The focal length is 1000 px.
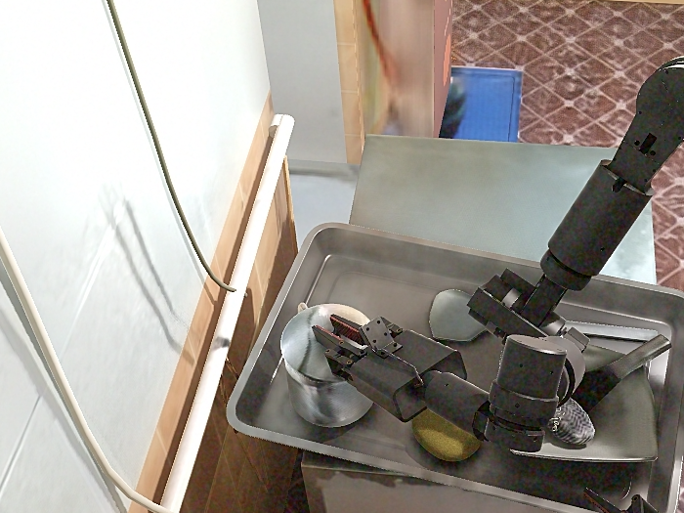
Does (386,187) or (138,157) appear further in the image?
(386,187)

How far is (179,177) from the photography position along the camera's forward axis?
1284mm

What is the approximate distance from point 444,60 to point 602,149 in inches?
43.73

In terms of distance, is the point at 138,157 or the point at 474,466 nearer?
the point at 138,157

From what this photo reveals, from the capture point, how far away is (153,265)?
1218 mm

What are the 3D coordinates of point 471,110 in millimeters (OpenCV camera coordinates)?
(373, -419, 2889)

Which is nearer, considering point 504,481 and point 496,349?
point 504,481

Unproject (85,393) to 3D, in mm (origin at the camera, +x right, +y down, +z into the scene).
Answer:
(-266, 142, 1046)

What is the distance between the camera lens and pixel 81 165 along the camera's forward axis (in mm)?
995

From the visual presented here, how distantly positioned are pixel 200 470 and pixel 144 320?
1.224ft

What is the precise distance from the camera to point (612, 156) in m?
1.685

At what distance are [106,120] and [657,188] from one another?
196.8cm

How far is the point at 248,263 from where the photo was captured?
1.507 m

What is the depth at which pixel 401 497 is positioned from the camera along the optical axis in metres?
1.361

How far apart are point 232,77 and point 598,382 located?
681 mm

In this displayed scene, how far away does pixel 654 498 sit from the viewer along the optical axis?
1.251 meters

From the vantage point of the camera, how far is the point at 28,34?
87.2 cm
